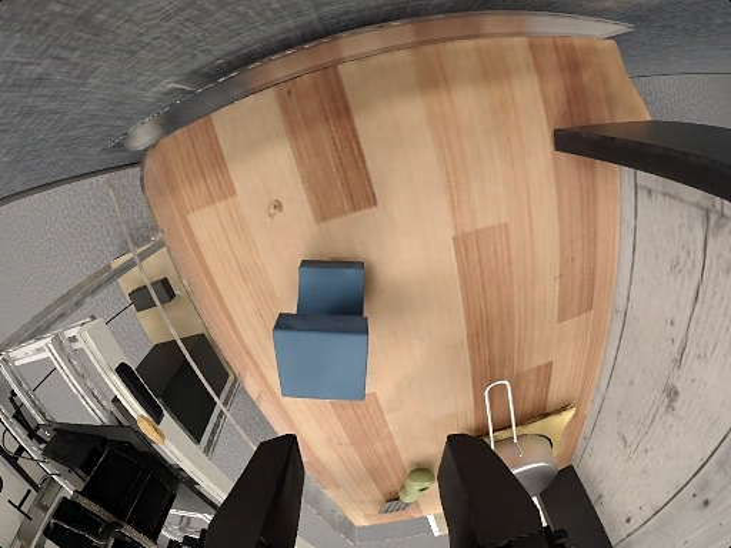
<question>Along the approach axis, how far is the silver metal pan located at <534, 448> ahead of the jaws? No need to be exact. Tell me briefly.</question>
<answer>Close to 0.06 metres.</answer>
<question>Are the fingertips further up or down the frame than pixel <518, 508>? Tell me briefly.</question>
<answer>In the frame, the fingertips appear further up.</answer>
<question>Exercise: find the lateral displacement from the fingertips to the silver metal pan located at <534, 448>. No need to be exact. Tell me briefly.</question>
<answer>Roughly 0.13 metres to the right.</answer>
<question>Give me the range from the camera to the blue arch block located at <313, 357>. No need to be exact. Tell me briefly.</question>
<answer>Its depth is about 0.10 metres.</answer>
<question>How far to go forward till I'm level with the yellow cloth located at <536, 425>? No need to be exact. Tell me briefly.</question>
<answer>Approx. 0.08 metres.</answer>
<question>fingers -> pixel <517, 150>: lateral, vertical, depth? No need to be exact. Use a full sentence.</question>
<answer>Travel 0.07 metres to the right, 0.09 metres up and 0.08 metres forward.</answer>
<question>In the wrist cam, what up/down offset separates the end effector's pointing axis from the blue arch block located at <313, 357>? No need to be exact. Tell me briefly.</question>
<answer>The blue arch block located at <313, 357> is 0.03 metres up.</answer>
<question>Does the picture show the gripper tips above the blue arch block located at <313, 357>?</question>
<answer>No.</answer>
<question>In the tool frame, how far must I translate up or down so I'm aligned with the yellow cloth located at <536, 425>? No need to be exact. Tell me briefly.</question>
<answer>Go 0.09 metres down.</answer>
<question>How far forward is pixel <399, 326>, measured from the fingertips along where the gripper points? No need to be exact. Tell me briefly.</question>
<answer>Pixel <399, 326> is 0.08 metres ahead.</answer>
